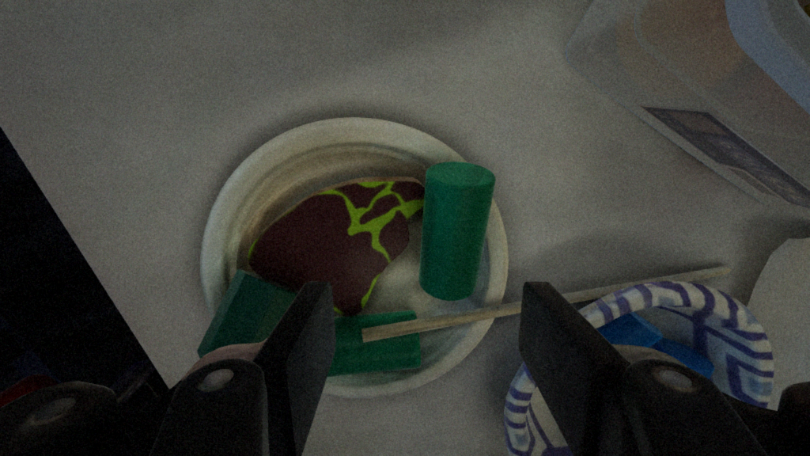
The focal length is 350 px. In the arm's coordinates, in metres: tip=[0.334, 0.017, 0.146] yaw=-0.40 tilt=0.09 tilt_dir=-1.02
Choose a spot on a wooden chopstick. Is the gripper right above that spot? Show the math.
Wooden chopstick: at (463, 319)
Spot straight below the gripper: (405, 230)
Offset right in the picture ≈ 0.029 m
Offset up in the picture ≈ -0.044 m
Picture right, in the arm's axes = (cos(yaw), sin(yaw)) = (cos(-0.40), sin(-0.40)) = (0.921, -0.389)
Picture up, in the arm's axes = (-sin(yaw), cos(yaw)) = (0.389, 0.921)
Move = offset right · picture right + offset up · picture up = 0.029 · (0.921, -0.389) + (-0.044) · (0.389, 0.921) = (0.010, -0.052) m
Target = tip + move = (0.334, 0.017) + (0.010, -0.052) = (0.344, -0.035) m
Distance to move = √(0.010² + (-0.052)²) = 0.053 m
Lined up (within 0.02 m)? 0.053 ≥ 0.02, so no
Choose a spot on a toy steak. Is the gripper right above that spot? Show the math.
Toy steak: at (331, 227)
Spot straight below the gripper: (405, 230)
Offset right in the picture ≈ -0.036 m
Offset up in the picture ≈ 0.002 m
Picture right, in the arm's axes = (cos(yaw), sin(yaw)) = (cos(-0.40), sin(-0.40)) = (0.921, -0.389)
Picture up, in the arm's axes = (-sin(yaw), cos(yaw)) = (0.389, 0.921)
Move = offset right · picture right + offset up · picture up = -0.036 · (0.921, -0.389) + 0.002 · (0.389, 0.921) = (-0.032, 0.016) m
Target = tip + move = (0.334, 0.017) + (-0.032, 0.016) = (0.302, 0.033) m
Distance to move = √((-0.032)² + 0.016²) = 0.036 m
Lined up (within 0.02 m)? 0.036 ≥ 0.02, so no
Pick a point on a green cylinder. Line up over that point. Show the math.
Green cylinder: at (450, 276)
Spot straight below the gripper: (405, 230)
Offset right in the picture ≈ 0.019 m
Offset up in the picture ≈ -0.016 m
Picture right, in the arm's axes = (cos(yaw), sin(yaw)) = (cos(-0.40), sin(-0.40)) = (0.921, -0.389)
Picture up, in the arm's axes = (-sin(yaw), cos(yaw)) = (0.389, 0.921)
Move = offset right · picture right + offset up · picture up = 0.019 · (0.921, -0.389) + (-0.016) · (0.389, 0.921) = (0.011, -0.022) m
Target = tip + move = (0.334, 0.017) + (0.011, -0.022) = (0.345, -0.005) m
Distance to move = √(0.011² + (-0.022)²) = 0.025 m
Lined up before moving (within 0.02 m)? 0.025 ≥ 0.02, so no
